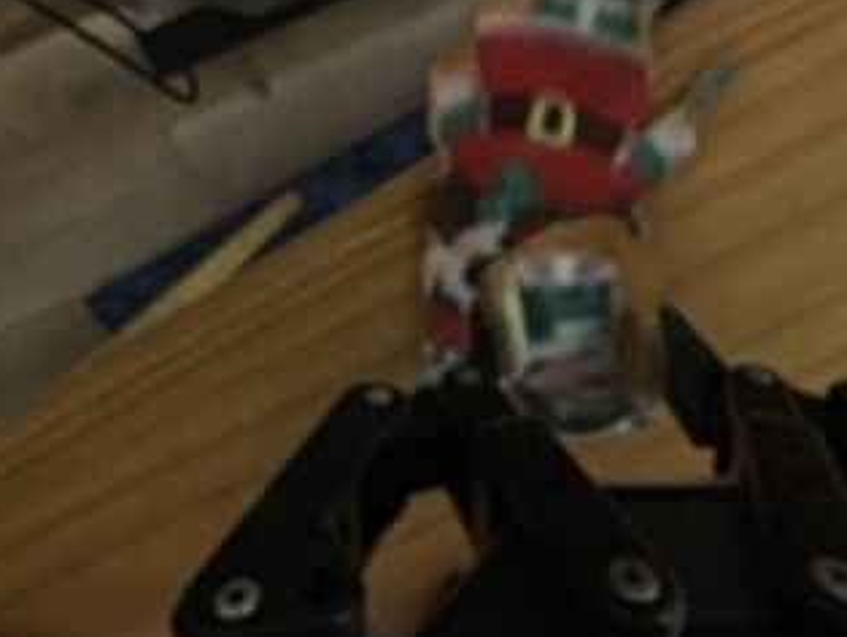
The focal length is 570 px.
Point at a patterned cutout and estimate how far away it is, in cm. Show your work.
Position in the image: (565, 139)
Opposite edges: (426, 90), (641, 205)
Size in the image = √((641 - 426)² + (205 - 90)²) = 244 px
True size ≈ 8.0 cm
Depth = focal length × true size / size in the image = 570 × 8.0 / 244 = 18.7 cm
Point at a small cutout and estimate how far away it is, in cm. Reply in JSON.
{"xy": [589, 395], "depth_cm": 17.3}
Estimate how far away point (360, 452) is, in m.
0.100
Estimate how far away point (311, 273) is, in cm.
19.8
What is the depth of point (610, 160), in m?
0.187
